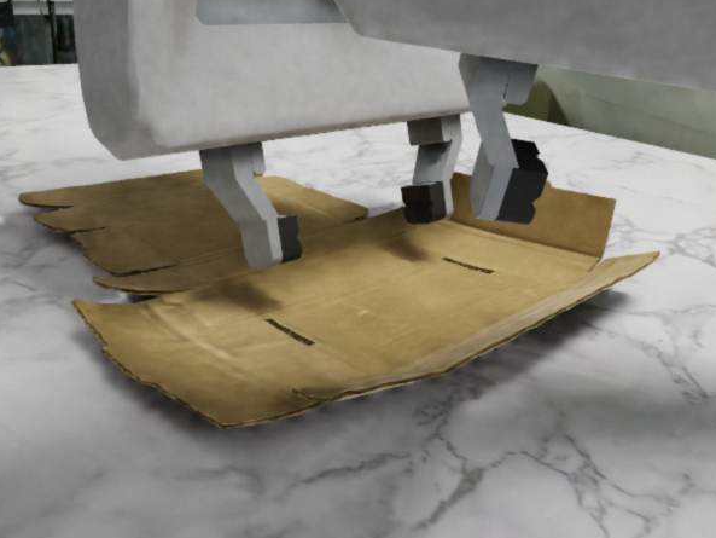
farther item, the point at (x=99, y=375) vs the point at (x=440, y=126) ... point at (x=440, y=126)
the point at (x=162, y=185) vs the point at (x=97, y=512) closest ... point at (x=97, y=512)
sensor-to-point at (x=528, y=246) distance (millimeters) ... 369
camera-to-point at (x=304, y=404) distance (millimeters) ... 235
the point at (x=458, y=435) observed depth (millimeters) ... 234
